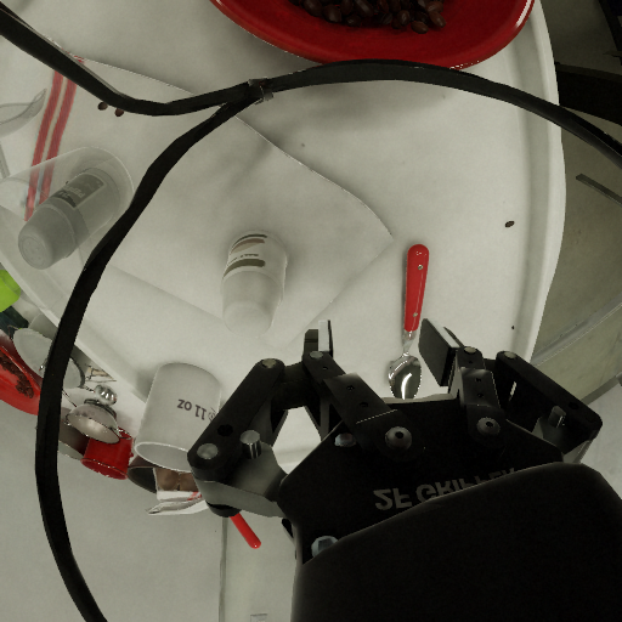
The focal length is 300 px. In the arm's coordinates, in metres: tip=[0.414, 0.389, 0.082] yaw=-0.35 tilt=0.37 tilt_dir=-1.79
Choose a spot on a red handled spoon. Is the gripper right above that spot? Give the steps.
Red handled spoon: at (402, 379)
Going straight down, the gripper lands at: (356, 265)
Error right in the picture ≈ 0.065 m
Error up in the picture ≈ -0.150 m
Picture right, in the arm's axes = (cos(yaw), sin(yaw)) = (cos(-0.35), sin(-0.35)) = (0.939, -0.343)
Picture up, in the arm's axes = (-sin(yaw), cos(yaw)) = (0.343, 0.939)
Move = error right × picture right + error up × picture up = 0.065 × (0.939, -0.343) + (-0.150) × (0.343, 0.939) = (0.010, -0.163) m
Target = tip + move = (0.414, 0.389) + (0.010, -0.163) = (0.424, 0.226) m
Distance to move = √(0.010² + (-0.163)²) = 0.163 m
Lined up (within 0.02 m)? 0.163 ≥ 0.02, so no
